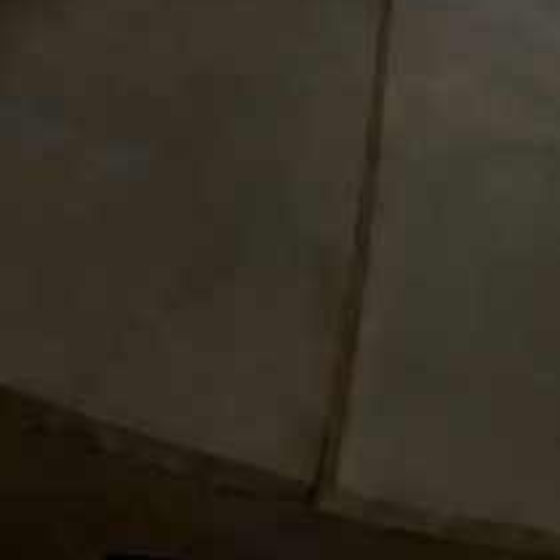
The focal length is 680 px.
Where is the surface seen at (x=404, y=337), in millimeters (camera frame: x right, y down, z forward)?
(25, 12, 139)

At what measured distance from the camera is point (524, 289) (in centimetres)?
15.7

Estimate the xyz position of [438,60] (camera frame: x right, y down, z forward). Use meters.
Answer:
(0.054, -0.072, 0.215)

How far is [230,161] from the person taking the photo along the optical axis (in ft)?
0.523

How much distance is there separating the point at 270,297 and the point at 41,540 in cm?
11.4

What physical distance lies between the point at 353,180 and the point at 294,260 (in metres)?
0.032

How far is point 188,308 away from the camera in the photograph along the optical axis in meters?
0.131

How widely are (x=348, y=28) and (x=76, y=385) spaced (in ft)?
0.502

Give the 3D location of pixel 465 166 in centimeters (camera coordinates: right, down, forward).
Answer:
(5.1, -3.0, 18.1)

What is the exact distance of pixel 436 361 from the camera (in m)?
0.137

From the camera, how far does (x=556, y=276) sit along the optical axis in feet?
0.532

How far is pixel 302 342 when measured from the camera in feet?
0.435

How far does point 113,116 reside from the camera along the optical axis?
15.9 cm

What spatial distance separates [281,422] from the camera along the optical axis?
121 mm

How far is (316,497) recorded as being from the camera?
12.8cm
